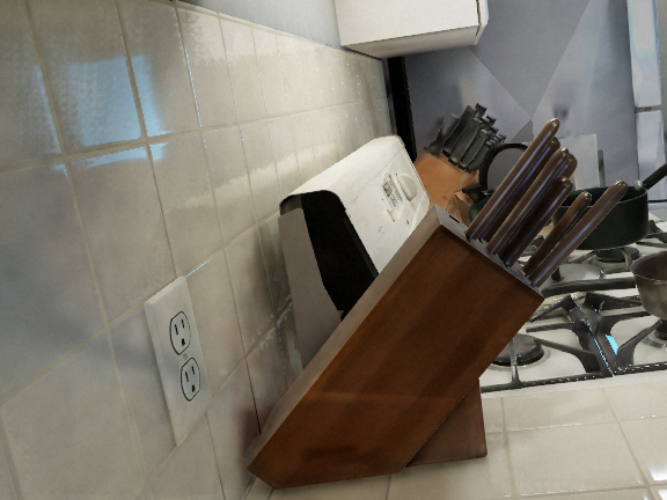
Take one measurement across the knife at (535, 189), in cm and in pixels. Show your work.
Physical span ≈ 11.4 cm
Edges: (488, 254), (566, 148)
Span in the image = sqrt((566 - 488)^2 + (254 - 148)^2) = 132 px
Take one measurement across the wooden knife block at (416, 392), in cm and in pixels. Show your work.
Physical span ≈ 18.3 cm
Edges: (336, 329), (487, 448)
Span in the image = sqrt((487 - 336)^2 + (448 - 329)^2) = 192 px
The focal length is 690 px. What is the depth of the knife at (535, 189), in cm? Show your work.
Distance = focal length * physical span / span in the image = 690 * 11.4 / 132 = 59.6 cm
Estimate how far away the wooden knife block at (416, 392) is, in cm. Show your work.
Distance = focal length * physical span / span in the image = 690 * 18.3 / 192 = 65.8 cm
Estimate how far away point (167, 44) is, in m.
0.578
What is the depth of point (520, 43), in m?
2.110
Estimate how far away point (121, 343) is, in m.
0.453
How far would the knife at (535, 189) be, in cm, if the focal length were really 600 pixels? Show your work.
Distance = focal length * physical span / span in the image = 600 * 11.4 / 132 = 51.8 cm
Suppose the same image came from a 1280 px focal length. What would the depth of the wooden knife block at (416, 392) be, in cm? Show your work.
Distance = focal length * physical span / span in the image = 1280 * 18.3 / 192 = 122.0 cm
